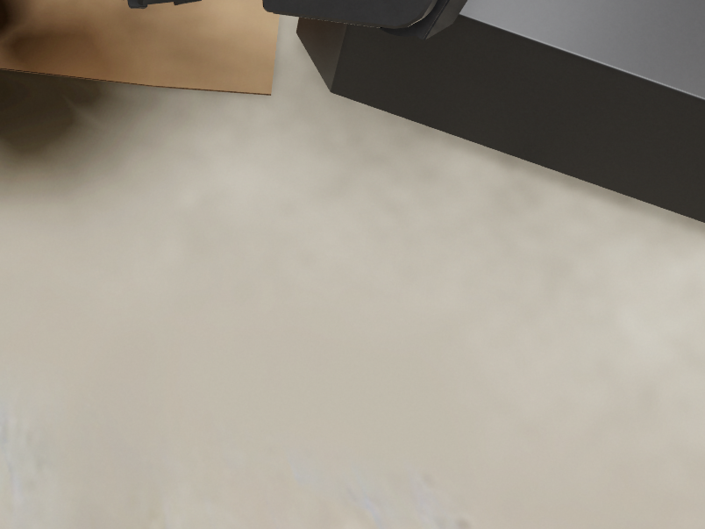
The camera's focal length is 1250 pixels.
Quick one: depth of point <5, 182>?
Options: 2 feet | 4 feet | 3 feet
4 feet

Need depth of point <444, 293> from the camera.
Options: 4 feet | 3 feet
4 feet

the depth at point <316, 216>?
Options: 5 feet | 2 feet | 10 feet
5 feet

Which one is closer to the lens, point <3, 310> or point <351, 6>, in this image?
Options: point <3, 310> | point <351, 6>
point <351, 6>

